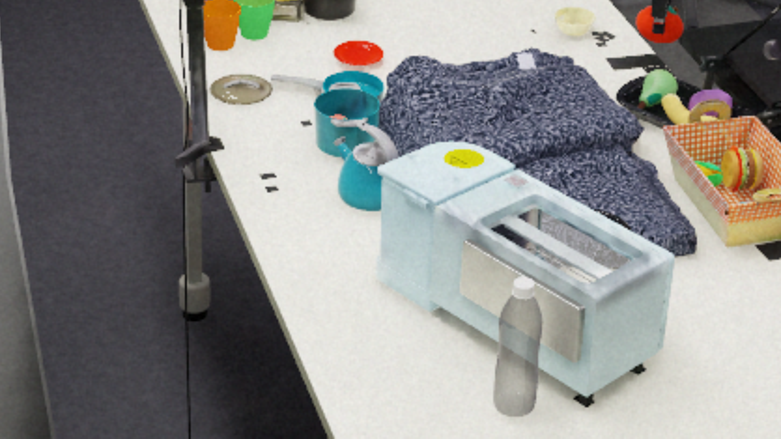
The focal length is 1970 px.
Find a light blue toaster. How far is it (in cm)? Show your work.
Position in the image: (440, 208)
Endpoints: (383, 179), (663, 348)
Size in pixels = √((663 − 383)² + (348 − 179)²) = 327 px
True size ≈ 49.5 cm
Depth = focal length × true size ÷ size in pixels = 1970 × 49.5 ÷ 327 = 298.2 cm
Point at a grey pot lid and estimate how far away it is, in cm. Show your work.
Position in the image: (232, 92)
Endpoints: (209, 89), (272, 89)
Size in pixels = 272 − 209 = 63 px
True size ≈ 11.4 cm
Depth = focal length × true size ÷ size in pixels = 1970 × 11.4 ÷ 63 = 356.5 cm
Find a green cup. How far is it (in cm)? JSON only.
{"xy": [256, 27], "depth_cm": 374.7}
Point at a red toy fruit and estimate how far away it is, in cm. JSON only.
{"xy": [643, 15], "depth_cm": 354.2}
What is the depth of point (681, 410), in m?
2.88
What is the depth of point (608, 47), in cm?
385.8
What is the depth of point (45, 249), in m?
4.47
